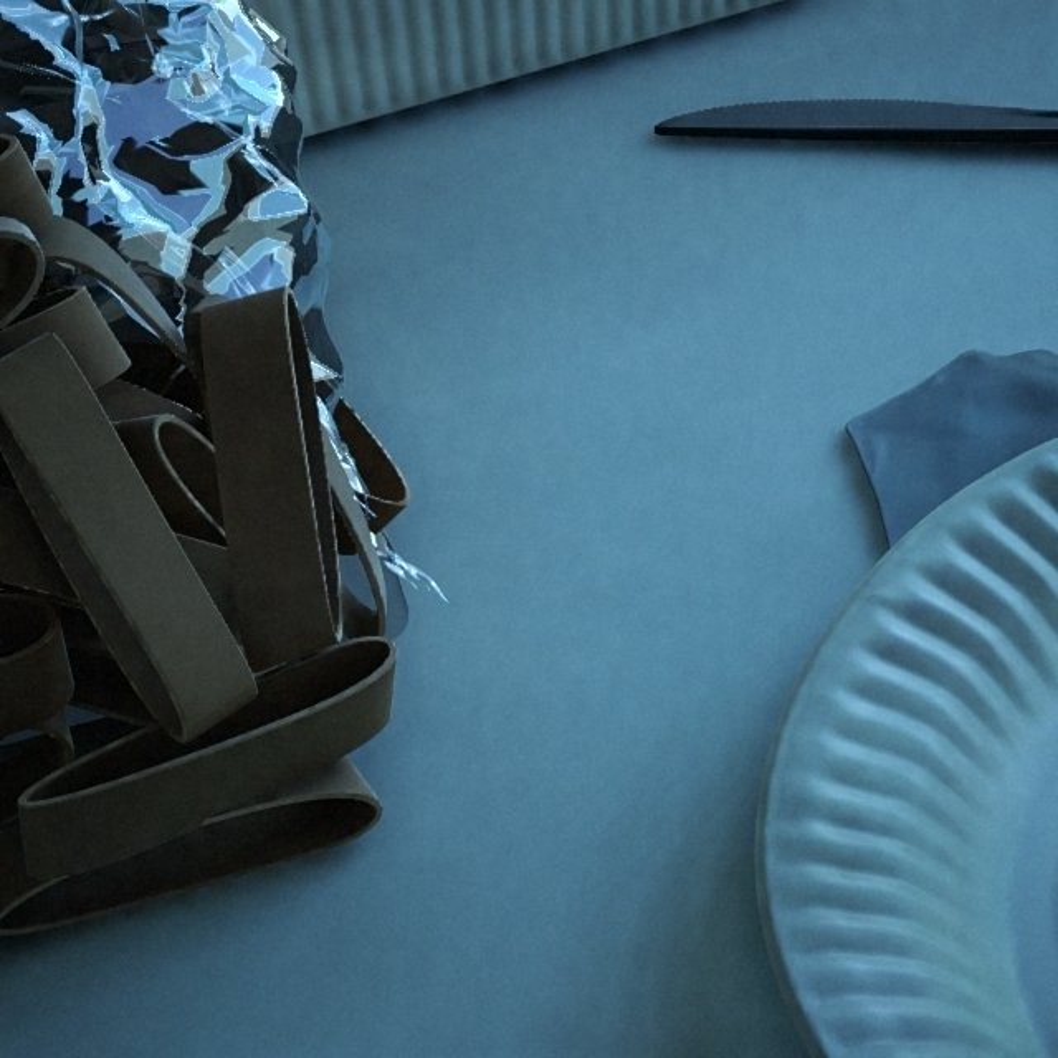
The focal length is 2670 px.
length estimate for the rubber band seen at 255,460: 5 cm
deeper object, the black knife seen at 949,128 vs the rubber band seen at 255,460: The black knife
